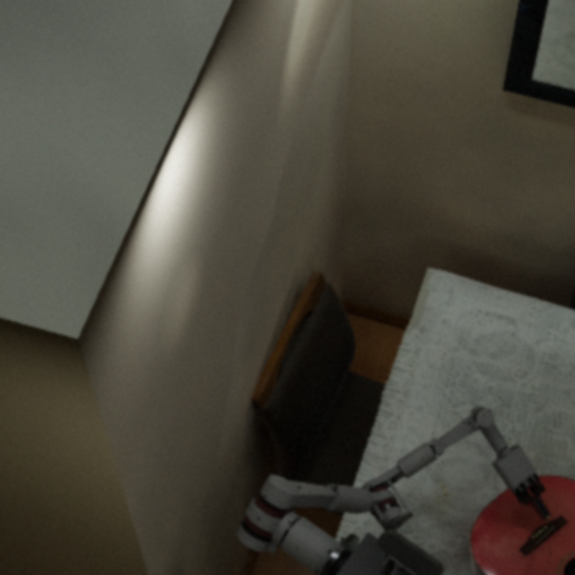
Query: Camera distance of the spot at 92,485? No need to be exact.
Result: 292 cm
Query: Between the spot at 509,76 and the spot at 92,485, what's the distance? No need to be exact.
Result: 168 cm
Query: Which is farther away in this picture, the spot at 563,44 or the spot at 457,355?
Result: The spot at 457,355
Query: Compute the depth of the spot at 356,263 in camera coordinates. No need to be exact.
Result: 501 cm
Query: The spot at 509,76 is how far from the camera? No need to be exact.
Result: 387 cm
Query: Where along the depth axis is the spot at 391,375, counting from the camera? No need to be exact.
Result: 431 cm
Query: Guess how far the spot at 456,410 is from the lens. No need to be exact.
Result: 425 cm
